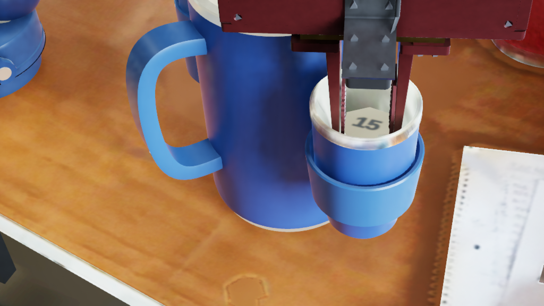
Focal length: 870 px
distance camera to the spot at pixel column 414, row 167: 53.7 cm
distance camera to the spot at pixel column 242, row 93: 57.9 cm
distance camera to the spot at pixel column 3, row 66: 76.7 cm
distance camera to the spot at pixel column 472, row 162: 71.8 cm
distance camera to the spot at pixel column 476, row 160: 72.0 cm
